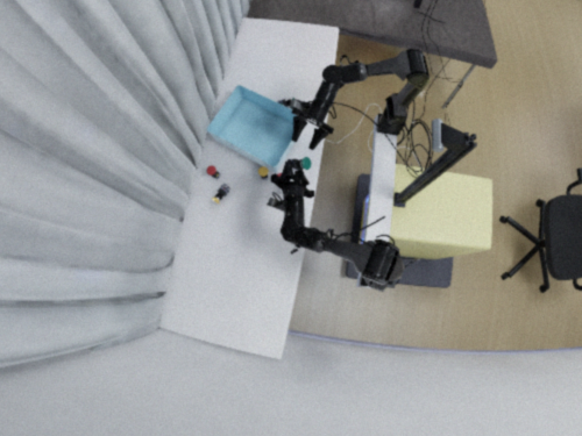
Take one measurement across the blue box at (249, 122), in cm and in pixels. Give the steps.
Actual size: about 32.5 cm
Opposite edges: (221, 107), (292, 146)
Apparent size = sqrt((292 - 221)^2 + (146 - 107)^2) = 81 px
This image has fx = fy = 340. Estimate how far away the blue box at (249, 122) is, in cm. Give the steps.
Depth = focal length * actual size / apparent size = 340 * 32.5 / 81 = 136.4 cm
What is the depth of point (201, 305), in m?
1.181
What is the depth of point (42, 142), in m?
0.530
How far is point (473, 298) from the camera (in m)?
1.685
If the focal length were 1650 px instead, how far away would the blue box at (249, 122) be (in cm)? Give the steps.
Depth = focal length * actual size / apparent size = 1650 * 32.5 / 81 = 662.0 cm
